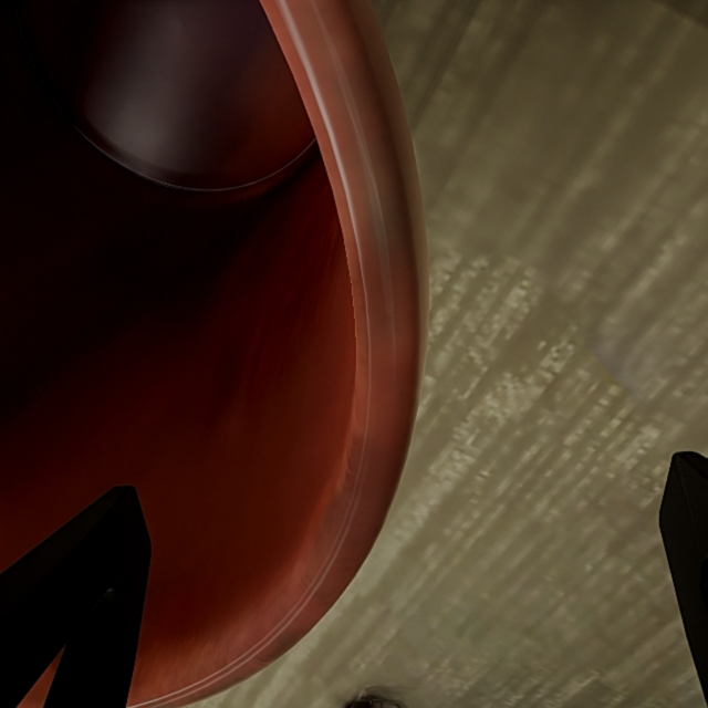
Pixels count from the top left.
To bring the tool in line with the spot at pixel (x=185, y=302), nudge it left.
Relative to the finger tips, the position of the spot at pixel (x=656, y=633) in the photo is lower.
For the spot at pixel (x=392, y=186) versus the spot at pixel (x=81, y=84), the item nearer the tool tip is the spot at pixel (x=392, y=186).
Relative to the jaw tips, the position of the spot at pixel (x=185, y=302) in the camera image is higher.
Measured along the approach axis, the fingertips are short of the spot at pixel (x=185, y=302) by 24.4 cm.
